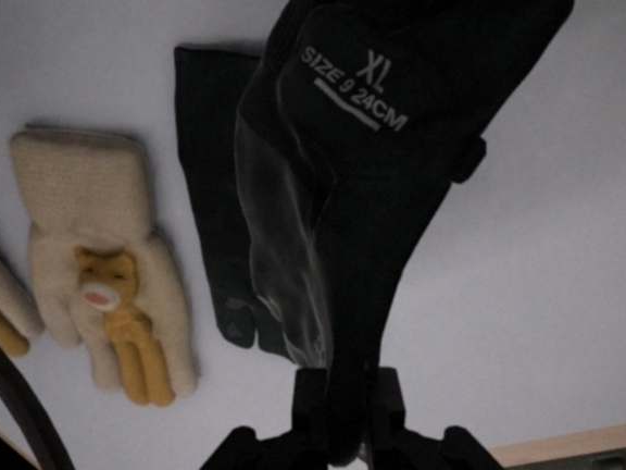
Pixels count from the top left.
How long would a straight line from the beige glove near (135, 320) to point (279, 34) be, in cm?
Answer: 23.3 centimeters.
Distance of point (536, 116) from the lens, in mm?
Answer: 256 millimeters.
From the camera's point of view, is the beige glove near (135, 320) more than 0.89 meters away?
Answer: No.
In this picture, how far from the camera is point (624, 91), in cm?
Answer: 24.2 centimeters.
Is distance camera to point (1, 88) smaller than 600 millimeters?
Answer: Yes.
